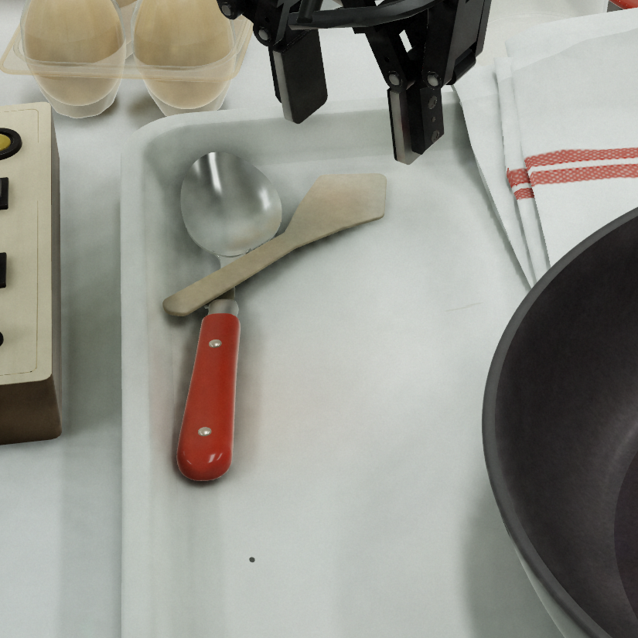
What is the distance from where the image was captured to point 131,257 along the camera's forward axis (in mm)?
806

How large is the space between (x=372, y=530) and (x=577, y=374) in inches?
3.57

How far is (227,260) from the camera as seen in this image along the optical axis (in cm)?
83.1

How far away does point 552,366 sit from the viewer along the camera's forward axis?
718 mm

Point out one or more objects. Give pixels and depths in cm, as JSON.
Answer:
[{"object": "spoon", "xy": [216, 206], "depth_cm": 86.4}, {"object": "wooden utensil", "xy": [353, 195], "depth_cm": 86.5}]

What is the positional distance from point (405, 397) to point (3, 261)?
0.541 ft

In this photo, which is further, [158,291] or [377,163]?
[377,163]

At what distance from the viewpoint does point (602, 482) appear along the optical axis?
711 millimetres

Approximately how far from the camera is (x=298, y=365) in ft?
2.57

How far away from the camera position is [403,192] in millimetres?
871

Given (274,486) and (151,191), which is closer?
(274,486)

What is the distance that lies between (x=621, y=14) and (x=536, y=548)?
12.12 inches

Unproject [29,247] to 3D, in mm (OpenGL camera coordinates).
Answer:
(-112, 28, -813)

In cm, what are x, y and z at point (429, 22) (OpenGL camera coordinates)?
(4.0, 10.9, -76.5)

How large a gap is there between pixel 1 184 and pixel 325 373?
0.17m

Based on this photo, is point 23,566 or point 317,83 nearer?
point 23,566

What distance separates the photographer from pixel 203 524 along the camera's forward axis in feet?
2.35

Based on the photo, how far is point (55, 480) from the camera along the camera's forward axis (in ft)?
2.45
